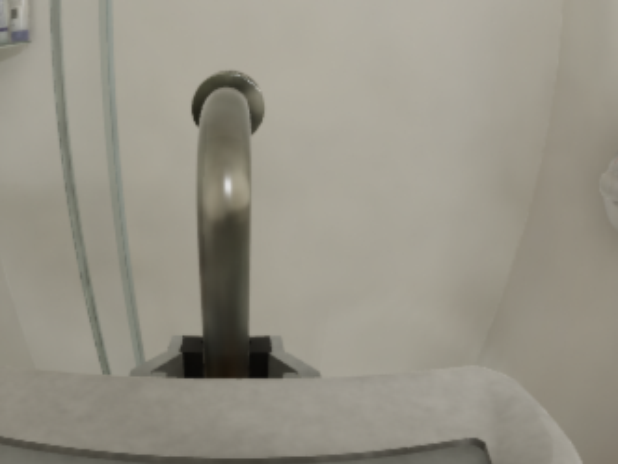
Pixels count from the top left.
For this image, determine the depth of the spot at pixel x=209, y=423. 4.0 inches
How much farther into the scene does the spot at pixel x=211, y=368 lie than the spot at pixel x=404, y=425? 1.9 inches
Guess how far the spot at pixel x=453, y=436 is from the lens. 4.0 inches
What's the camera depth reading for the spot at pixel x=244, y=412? 4.2 inches
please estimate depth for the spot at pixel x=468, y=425 4.2 inches
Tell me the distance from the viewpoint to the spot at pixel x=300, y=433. 4.0 inches
